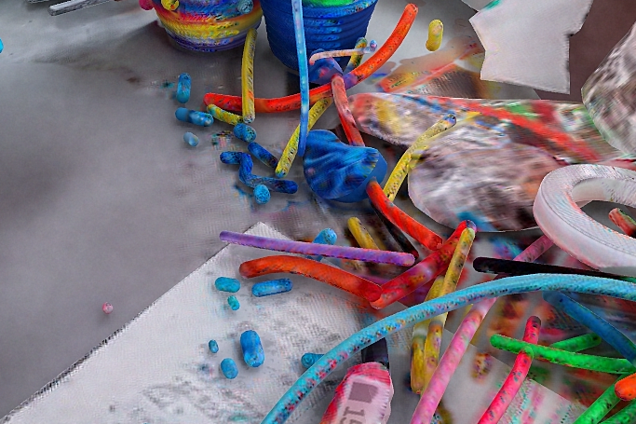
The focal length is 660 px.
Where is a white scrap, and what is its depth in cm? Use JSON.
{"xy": [519, 20], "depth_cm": 37.8}
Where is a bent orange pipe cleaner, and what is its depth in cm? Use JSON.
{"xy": [354, 287], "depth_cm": 26.4}
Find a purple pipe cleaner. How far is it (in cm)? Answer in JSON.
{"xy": [226, 238], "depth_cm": 28.6}
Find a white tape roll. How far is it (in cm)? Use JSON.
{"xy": [556, 215], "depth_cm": 26.5}
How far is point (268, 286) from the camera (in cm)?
27.2
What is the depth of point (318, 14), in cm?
35.0
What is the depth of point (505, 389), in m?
0.226
